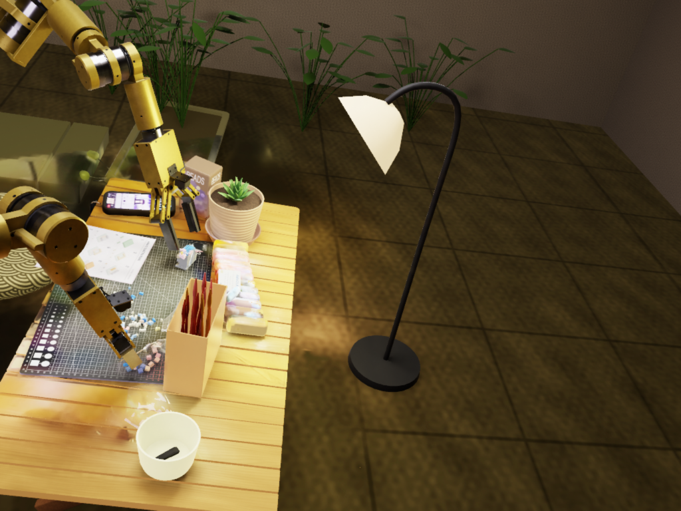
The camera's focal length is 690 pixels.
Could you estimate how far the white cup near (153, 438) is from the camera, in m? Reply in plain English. The distance from the camera to the white cup near (153, 438) is 1.09 meters.
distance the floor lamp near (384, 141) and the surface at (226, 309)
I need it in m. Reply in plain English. distance from the floor lamp near (384, 141) to the surface at (226, 309) is roughly 0.45 meters
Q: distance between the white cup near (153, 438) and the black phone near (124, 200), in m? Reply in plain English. The Euclidean distance from the white cup near (153, 438) to the black phone near (124, 200) measures 0.71 meters.
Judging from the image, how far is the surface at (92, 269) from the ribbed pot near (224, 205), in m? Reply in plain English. A straight line from the surface at (92, 269) to the ribbed pot near (224, 205) would be 0.31 meters long.
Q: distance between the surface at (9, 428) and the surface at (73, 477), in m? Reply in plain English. The distance from the surface at (9, 428) to the surface at (73, 477) is 0.14 meters.
